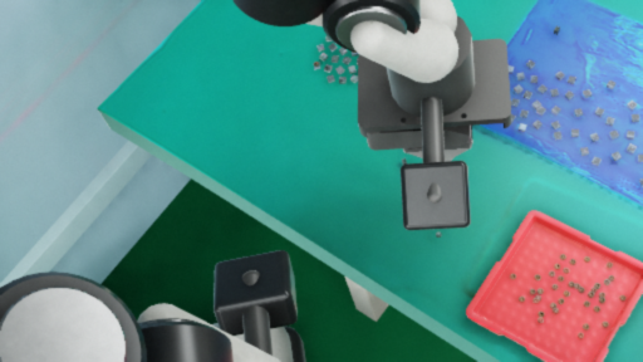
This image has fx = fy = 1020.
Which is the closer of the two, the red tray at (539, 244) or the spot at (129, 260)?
red tray at (539, 244)
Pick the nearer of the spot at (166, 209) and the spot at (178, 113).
spot at (178, 113)
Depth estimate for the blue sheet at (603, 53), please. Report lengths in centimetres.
83.6
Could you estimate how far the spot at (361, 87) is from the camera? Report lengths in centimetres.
69.6
